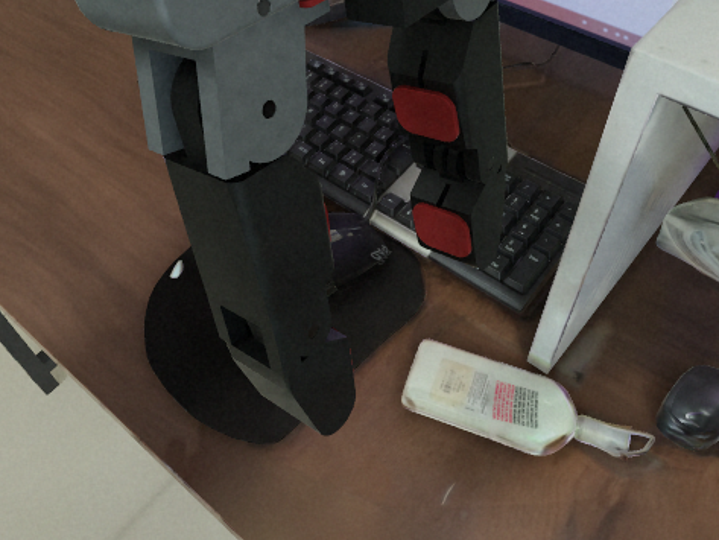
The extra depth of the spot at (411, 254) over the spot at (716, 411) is 10.0 cm.
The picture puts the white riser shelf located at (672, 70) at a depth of 26.6 cm.
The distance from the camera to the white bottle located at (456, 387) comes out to 45.0 cm.
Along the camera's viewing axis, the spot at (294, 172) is 22.8 cm out.
